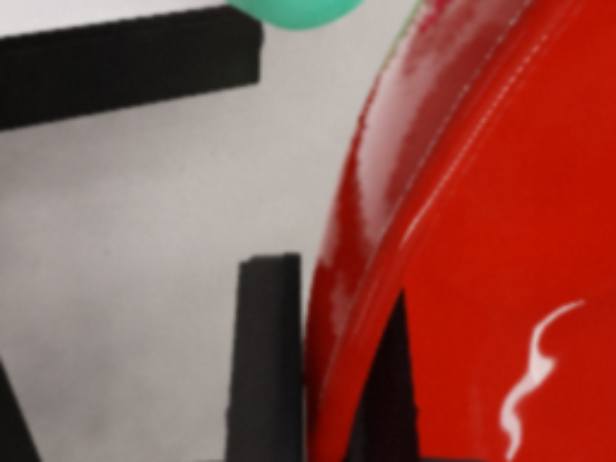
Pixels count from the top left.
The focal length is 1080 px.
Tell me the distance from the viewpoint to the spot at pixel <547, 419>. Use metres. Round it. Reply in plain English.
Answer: Depth: 0.18 meters.
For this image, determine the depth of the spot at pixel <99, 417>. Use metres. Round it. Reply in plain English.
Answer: Around 1.15 meters.
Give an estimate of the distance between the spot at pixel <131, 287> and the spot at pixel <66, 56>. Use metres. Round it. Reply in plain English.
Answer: About 0.31 meters, straight-line.
